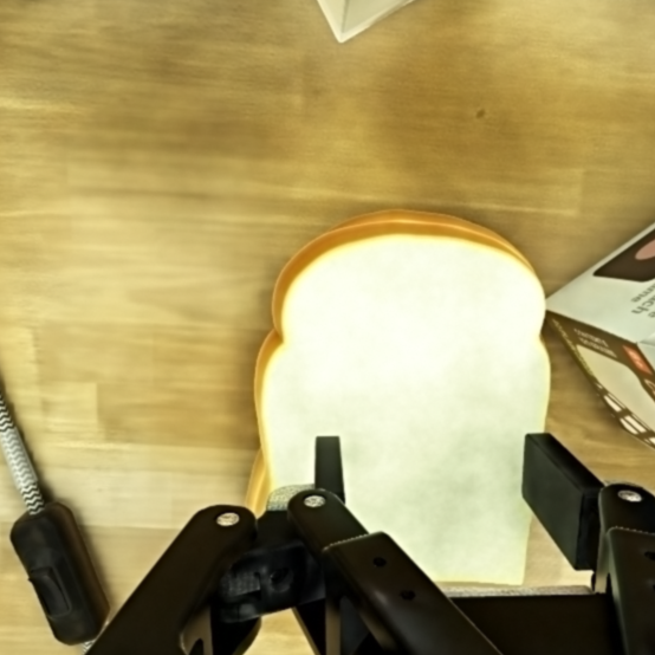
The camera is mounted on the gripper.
range the point at (91, 479) to the lamp cord switch at (49, 536) ... 2.7 centimeters
farther object (the point at (161, 614) | the point at (253, 318)) ... the point at (253, 318)
the lamp cord switch at (49, 536) range from camera ... 22.2 centimeters
